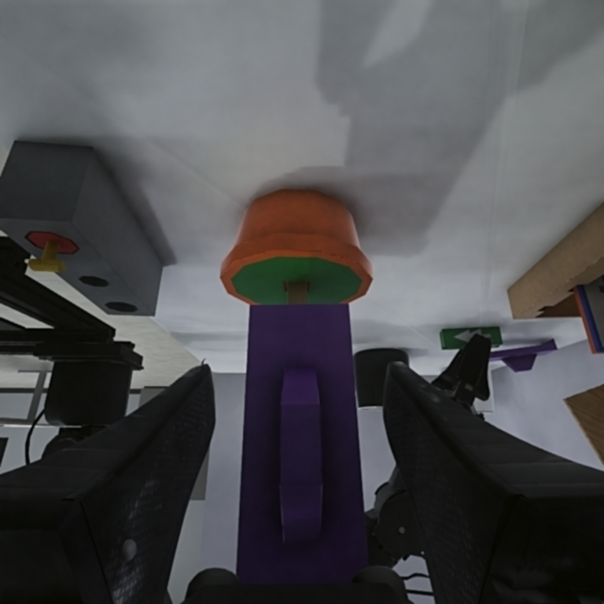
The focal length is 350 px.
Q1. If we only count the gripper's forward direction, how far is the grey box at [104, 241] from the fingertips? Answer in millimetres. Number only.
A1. 84

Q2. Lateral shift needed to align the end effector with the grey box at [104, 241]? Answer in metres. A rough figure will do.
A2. left by 0.10

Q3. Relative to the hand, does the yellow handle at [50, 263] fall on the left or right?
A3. left

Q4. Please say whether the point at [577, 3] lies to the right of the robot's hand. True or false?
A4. True.

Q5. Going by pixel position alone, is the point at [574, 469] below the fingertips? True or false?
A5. True.

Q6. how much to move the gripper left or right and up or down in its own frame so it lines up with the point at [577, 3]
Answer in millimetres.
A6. right by 91, up by 121

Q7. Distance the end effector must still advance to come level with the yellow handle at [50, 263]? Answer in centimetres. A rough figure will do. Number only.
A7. 6

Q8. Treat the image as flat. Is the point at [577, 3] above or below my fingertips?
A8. Above.

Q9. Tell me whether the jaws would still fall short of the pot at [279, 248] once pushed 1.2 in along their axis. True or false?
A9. True.

